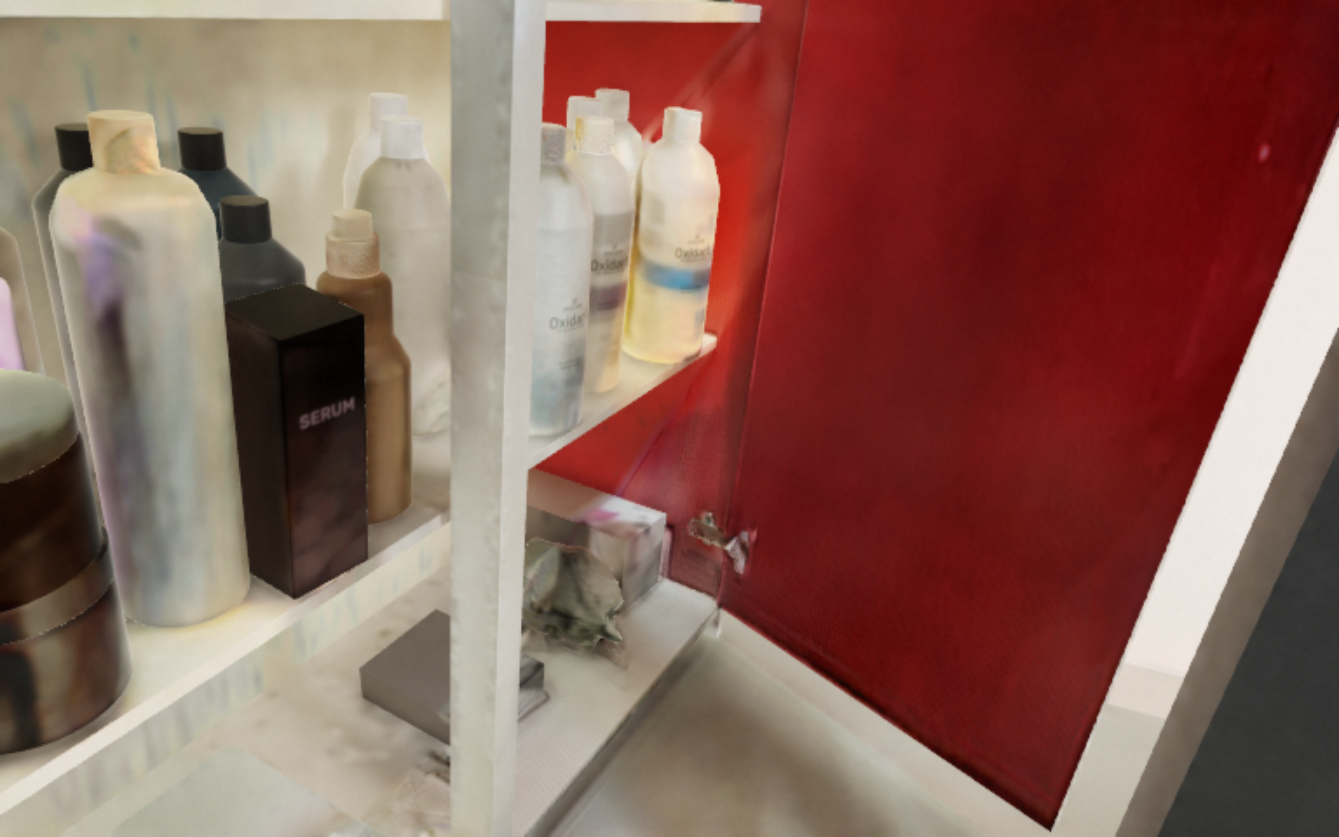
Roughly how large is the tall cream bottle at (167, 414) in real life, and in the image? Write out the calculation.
True span: about 29.6 cm
Edge pixels: (111, 110), (206, 622)
Span in pixels = sqrt((206 - 111)^2 + (622 - 110)^2) = 521 px
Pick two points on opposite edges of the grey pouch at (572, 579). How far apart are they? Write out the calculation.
True span: about 11.2 cm
Edge pixels: (571, 639), (574, 547)
Span in pixels = sqrt((574 - 571)^2 + (639 - 547)^2) = 92 px
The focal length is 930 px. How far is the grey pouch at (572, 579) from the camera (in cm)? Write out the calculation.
Depth = focal length * true span / span in pixels = 930 * 11.2 / 92 = 113.2 cm
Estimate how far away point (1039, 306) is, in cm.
82.0
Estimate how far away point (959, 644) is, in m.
0.970
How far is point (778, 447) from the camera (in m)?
1.083
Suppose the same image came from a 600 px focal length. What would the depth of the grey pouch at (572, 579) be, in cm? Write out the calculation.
Depth = focal length * true span / span in pixels = 600 * 11.2 / 92 = 73.0 cm
